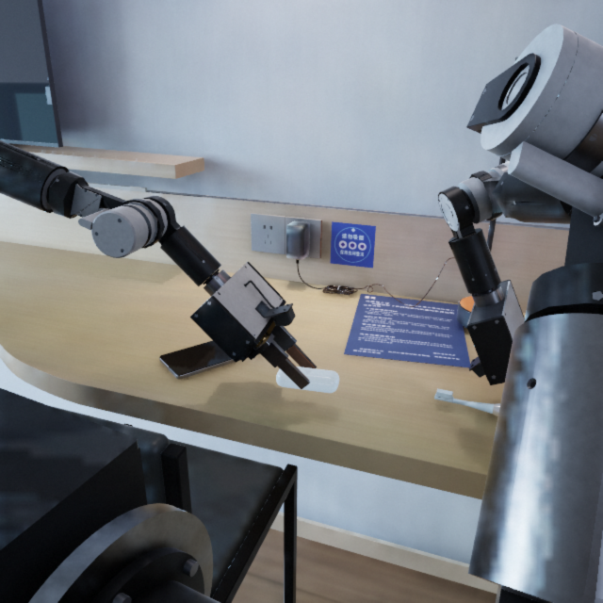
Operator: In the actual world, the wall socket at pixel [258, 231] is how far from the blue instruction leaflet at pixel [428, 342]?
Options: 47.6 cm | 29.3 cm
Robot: 47.6 cm
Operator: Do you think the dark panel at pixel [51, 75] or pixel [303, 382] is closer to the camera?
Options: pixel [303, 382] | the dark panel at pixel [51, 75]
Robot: pixel [303, 382]
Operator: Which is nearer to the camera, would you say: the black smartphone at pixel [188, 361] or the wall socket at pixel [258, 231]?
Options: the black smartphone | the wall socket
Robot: the black smartphone
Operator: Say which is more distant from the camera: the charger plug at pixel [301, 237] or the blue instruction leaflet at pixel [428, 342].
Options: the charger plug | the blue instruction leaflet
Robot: the charger plug
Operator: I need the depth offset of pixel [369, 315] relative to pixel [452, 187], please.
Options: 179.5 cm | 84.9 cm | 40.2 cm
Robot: 40.2 cm
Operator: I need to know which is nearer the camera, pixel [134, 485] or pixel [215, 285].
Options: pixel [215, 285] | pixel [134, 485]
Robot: pixel [134, 485]
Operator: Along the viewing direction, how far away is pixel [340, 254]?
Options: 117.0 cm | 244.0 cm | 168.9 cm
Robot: 117.0 cm
